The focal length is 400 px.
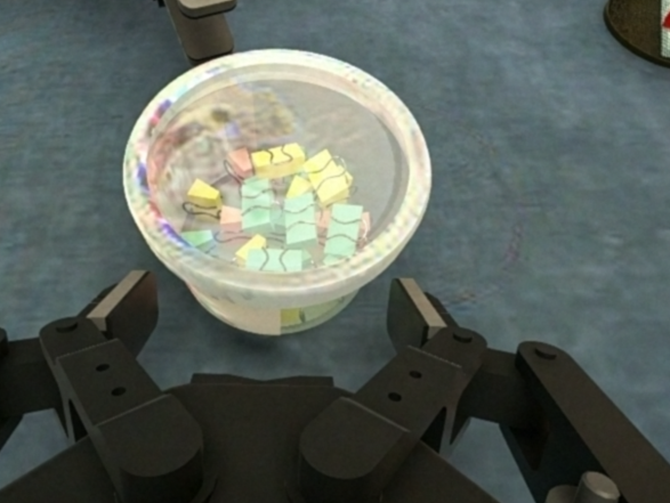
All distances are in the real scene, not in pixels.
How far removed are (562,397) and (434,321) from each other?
0.036 meters

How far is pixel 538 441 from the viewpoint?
103 mm

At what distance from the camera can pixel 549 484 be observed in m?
0.087

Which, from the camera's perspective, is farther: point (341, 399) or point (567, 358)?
point (567, 358)

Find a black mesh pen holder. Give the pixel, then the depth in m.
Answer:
[616,22], 0.283 m

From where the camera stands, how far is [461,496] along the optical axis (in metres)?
0.064

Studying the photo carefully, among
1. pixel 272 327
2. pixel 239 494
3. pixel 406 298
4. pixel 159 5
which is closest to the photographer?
pixel 239 494

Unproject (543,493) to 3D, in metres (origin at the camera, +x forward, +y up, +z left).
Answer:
(0.089, -0.050, -0.043)

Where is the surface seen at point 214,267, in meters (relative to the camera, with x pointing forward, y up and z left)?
(0.110, -0.005, 0.034)

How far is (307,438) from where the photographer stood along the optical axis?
0.061 meters

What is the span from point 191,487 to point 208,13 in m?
0.151

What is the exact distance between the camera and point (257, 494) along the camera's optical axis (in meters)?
0.060

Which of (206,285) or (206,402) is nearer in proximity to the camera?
(206,402)

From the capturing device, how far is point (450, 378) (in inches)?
3.27

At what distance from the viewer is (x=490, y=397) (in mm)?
105

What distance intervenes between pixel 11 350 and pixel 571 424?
12.5 centimetres

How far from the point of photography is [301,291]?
0.111 metres

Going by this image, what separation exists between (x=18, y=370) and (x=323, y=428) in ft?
0.253
